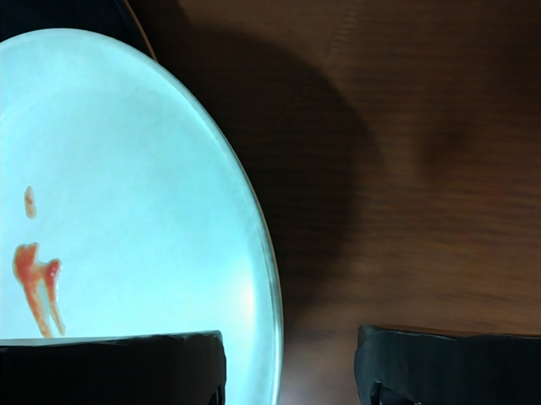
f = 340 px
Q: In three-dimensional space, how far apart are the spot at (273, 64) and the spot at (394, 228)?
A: Approximately 0.081 m.
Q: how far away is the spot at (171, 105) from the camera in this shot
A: Somewhere near 0.115 m.
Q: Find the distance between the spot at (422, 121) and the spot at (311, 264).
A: 0.071 m or so.
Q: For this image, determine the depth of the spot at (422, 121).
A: Somewhere near 0.130 m.
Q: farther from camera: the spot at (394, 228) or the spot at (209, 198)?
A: It's the spot at (394, 228).
